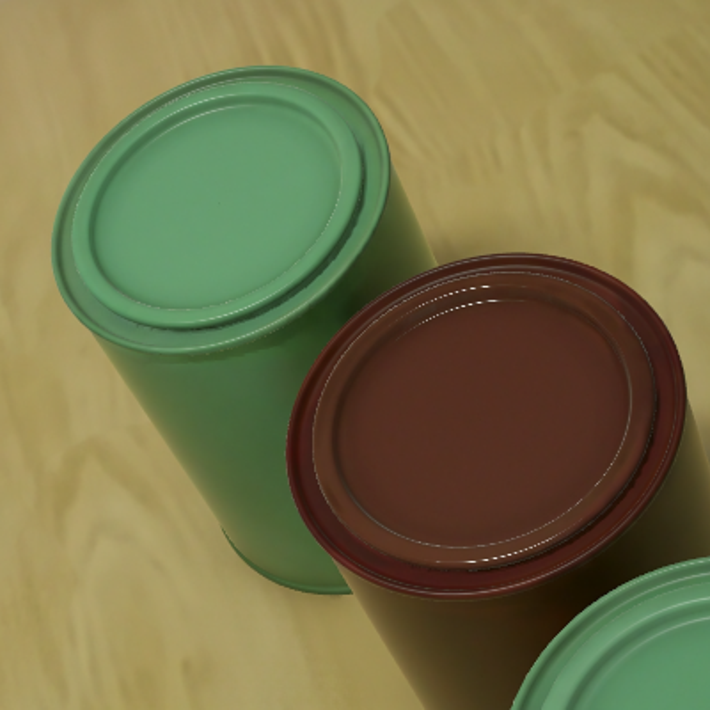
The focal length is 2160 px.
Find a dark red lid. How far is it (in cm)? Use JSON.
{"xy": [444, 453], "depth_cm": 54.3}
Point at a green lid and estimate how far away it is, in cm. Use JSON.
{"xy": [213, 235], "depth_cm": 61.3}
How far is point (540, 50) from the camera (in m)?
0.800
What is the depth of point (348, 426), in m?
0.558
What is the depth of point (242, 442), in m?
0.628
